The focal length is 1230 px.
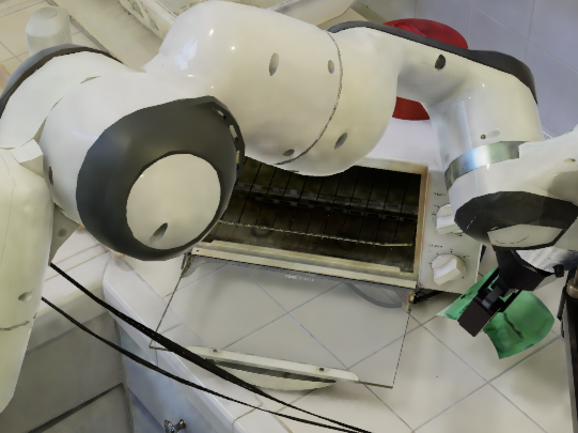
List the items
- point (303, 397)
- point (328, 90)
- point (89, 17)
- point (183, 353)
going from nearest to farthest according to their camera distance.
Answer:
point (328, 90)
point (183, 353)
point (303, 397)
point (89, 17)

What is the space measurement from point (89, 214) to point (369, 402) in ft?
2.02

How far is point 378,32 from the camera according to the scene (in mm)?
1005

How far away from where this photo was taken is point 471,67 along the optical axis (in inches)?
43.04

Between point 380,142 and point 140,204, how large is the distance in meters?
0.60

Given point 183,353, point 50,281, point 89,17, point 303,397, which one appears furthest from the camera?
point 89,17

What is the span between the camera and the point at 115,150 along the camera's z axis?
0.78 metres

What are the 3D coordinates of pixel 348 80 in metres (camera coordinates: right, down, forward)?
(0.044, -0.100, 0.906)

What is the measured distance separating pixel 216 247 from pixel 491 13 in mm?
522

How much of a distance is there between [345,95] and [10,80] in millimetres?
245

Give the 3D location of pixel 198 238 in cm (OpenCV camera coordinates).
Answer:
(-6.1, 1.5, 82.1)

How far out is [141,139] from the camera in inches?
30.69

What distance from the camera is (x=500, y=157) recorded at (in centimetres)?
106.4

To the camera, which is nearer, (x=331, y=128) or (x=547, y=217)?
(x=331, y=128)

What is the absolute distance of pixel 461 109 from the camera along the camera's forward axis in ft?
3.60

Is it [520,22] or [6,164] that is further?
[520,22]

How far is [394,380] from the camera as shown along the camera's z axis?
135.9cm

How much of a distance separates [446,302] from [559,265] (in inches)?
11.38

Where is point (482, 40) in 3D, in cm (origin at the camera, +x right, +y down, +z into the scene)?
(27.1, -24.7, 171.8)

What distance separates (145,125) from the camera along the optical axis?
788 millimetres

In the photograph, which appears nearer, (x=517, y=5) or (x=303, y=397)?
(x=303, y=397)

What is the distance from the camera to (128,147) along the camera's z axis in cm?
77.7

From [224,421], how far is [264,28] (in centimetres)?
59.2
